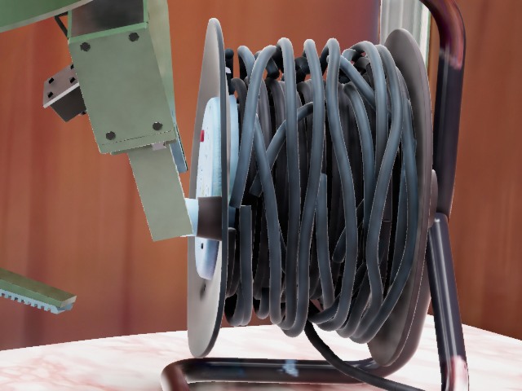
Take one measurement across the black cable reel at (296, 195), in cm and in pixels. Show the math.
Physical span ≈ 18.6 cm
Edge pixels: (188, 195), (453, 195)
Span in the image = 453 − 188 = 265 px
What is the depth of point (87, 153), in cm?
143.7
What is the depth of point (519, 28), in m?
1.50
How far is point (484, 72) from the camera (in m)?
1.54
